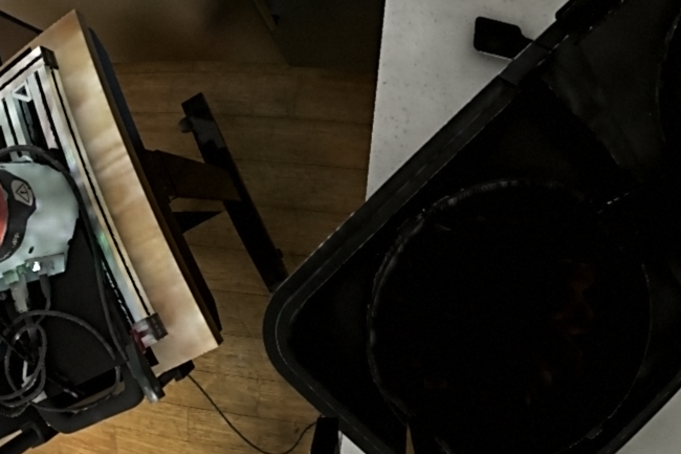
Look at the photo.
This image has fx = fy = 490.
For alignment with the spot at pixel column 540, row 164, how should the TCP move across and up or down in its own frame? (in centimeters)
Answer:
right: 8.1 cm, then up: 10.0 cm
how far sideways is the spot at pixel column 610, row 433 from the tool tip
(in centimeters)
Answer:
right: 11.8 cm
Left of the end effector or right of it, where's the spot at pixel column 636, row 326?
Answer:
right
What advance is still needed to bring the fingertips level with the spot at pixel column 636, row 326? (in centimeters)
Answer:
5.6 cm
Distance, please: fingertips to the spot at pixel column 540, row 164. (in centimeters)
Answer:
14.7 cm
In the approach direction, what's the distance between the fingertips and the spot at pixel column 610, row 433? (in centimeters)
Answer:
4.6 cm
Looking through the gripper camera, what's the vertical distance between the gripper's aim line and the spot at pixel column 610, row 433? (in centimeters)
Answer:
down: 2.8 cm
